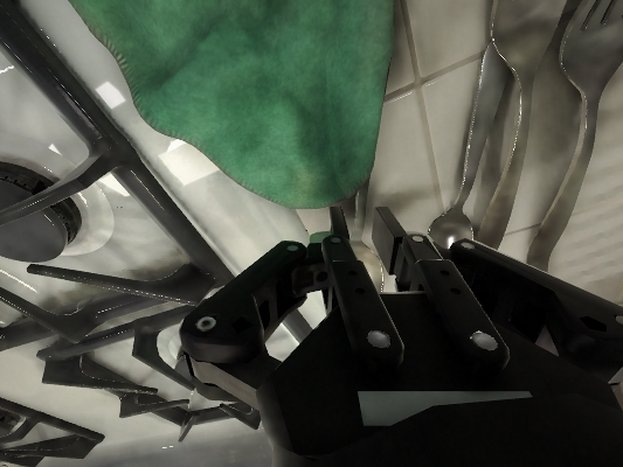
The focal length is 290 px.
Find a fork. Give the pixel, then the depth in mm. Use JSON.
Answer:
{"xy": [520, 37], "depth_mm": 119}

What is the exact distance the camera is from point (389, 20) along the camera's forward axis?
104 millimetres

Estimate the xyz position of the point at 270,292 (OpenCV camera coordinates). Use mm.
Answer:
(-15, 21, 101)

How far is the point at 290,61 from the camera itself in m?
0.115

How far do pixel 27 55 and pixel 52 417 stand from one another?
483 mm

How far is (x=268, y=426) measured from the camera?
0.214 ft

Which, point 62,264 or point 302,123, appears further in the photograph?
point 62,264

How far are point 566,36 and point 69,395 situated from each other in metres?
0.540

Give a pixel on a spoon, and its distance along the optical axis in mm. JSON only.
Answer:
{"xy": [486, 103], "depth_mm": 134}

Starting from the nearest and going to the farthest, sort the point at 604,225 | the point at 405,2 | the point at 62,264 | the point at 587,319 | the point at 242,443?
the point at 587,319 → the point at 405,2 → the point at 604,225 → the point at 62,264 → the point at 242,443

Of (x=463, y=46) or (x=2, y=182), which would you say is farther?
(x=2, y=182)

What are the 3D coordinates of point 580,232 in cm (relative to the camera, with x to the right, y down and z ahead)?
(17.0, 0.0, 18.8)

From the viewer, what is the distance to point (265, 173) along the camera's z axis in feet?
0.489

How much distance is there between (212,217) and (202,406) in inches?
13.28

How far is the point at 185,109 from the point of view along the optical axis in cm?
11.9

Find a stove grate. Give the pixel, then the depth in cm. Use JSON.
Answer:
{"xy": [78, 440], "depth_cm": 42.5}

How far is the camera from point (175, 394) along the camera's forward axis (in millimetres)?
385

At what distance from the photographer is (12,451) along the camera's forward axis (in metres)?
0.395

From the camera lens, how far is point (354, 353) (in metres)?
0.072

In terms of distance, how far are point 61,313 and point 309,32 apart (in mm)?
288
